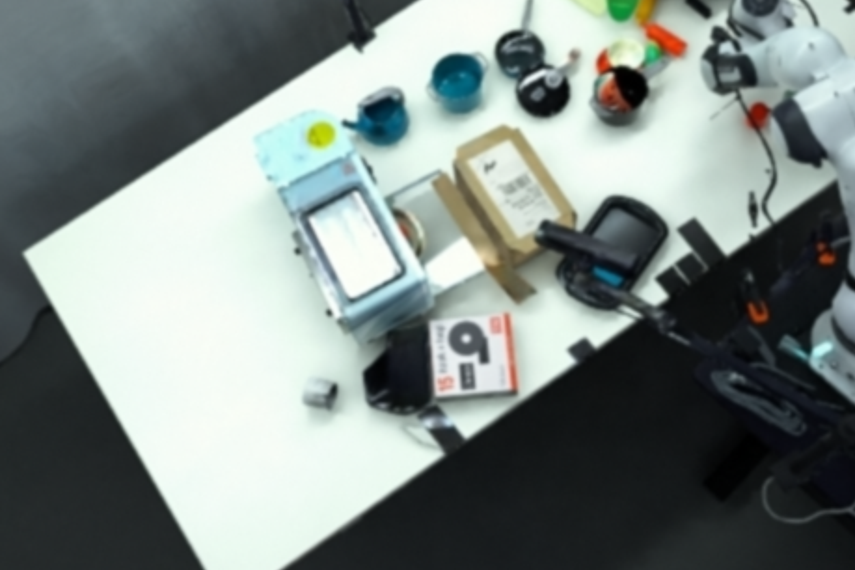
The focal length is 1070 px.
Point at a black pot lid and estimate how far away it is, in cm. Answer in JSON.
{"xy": [544, 86], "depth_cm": 236.1}
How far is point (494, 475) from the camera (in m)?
2.876
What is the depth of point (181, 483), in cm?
216.6
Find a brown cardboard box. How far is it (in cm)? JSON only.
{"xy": [515, 172], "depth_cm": 220.6}
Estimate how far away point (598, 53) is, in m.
2.417
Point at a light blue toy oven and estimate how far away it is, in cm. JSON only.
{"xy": [386, 271], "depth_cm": 206.9}
